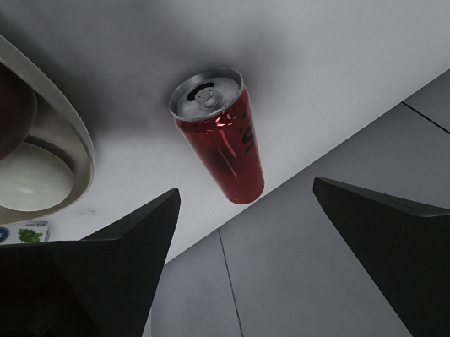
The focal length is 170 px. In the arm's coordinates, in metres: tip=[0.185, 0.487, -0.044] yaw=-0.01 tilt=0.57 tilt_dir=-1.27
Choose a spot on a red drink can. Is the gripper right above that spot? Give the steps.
Red drink can: pixel (215, 138)
Where the gripper would land: (231, 153)
Error right in the picture ≈ -0.010 m
Error up in the picture ≈ 0.019 m
Picture right, in the arm's axes = (cos(yaw), sin(yaw)) = (cos(-0.01), sin(-0.01)) = (1.000, -0.010)
Picture up, in the arm's axes = (-sin(yaw), cos(yaw)) = (0.010, 1.000)
Move = error right * picture right + error up * picture up = -0.010 * (1.000, -0.010) + 0.019 * (0.010, 1.000) = (-0.010, 0.019) m
New position = tip + move = (0.185, 0.487) + (-0.010, 0.019) = (0.175, 0.506) m
Length of the move = sqrt((-0.010)^2 + 0.019^2) = 0.021 m
Lined up (within 0.02 m)? 0.021 >= 0.02, so no
